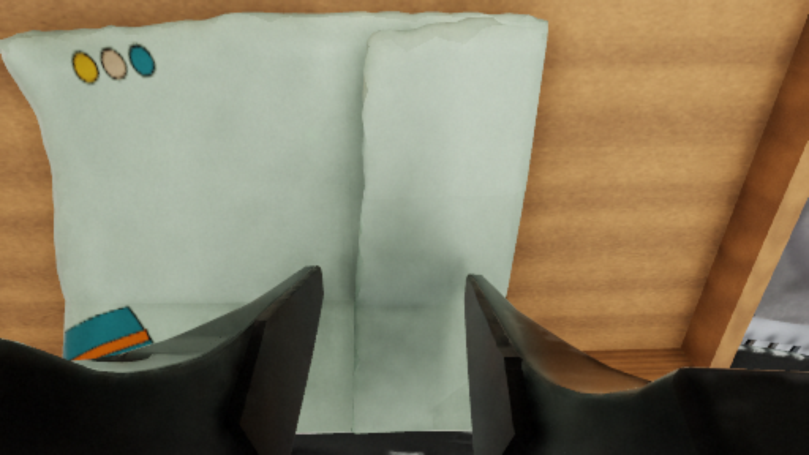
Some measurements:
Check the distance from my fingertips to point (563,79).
It measures 0.077m.
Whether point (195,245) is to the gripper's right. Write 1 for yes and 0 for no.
0
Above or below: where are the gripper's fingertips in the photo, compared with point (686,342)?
In the photo, the gripper's fingertips are above point (686,342).
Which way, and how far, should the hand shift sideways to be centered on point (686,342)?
Maybe 0.120m right.
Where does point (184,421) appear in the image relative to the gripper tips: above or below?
In the image, point (184,421) is below the gripper tips.
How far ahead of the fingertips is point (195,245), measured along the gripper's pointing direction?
Point (195,245) is 0.010m ahead.
